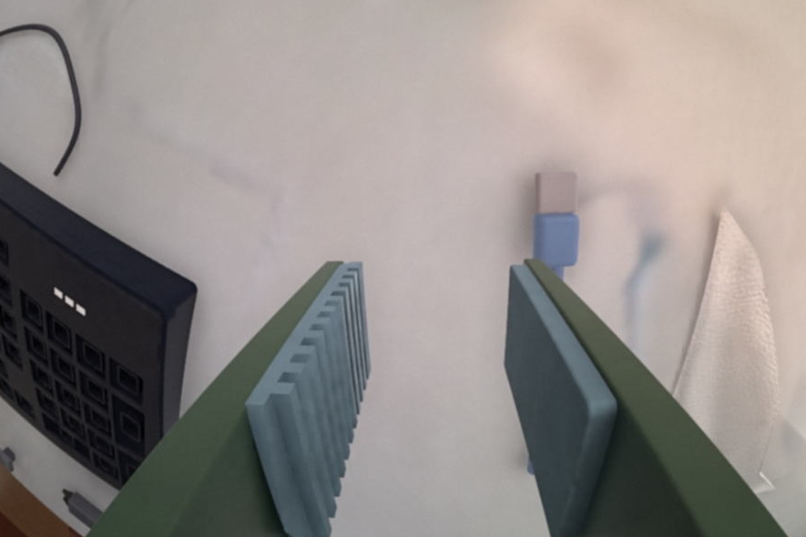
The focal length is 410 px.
(1) Tell me whether the surface at (742,445) or the dark grey tapered block at (83,511) is closer to the end effector's fingertips. Answer in a sentence.
Solution: Of the dark grey tapered block at (83,511) and the surface at (742,445), the fingertips are closer to the surface at (742,445).
(2) From the fingertips, how far forward (along the gripper axis) is the surface at (30,405) in metres? Answer in a sentence.
Solution: The along-axis distance from the fingertips to the surface at (30,405) works out to 0.033 m.
(3) Please say whether the surface at (30,405) lies to the right of the robot's hand. (Y/N)
Solution: N.
